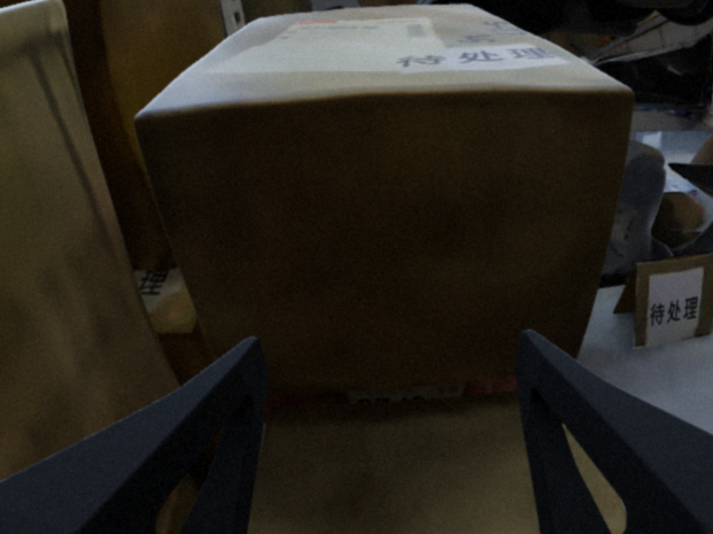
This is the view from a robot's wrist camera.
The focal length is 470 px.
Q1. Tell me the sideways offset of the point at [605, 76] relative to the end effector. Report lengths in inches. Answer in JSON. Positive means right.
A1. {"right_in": 2.5}

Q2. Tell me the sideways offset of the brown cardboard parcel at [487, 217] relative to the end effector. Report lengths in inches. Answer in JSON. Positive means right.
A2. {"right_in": 1.1}

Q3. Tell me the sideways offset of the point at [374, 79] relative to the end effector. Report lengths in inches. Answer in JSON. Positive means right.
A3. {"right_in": -0.2}

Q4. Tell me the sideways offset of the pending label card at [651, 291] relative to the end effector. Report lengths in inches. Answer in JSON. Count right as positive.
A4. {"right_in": 10.7}

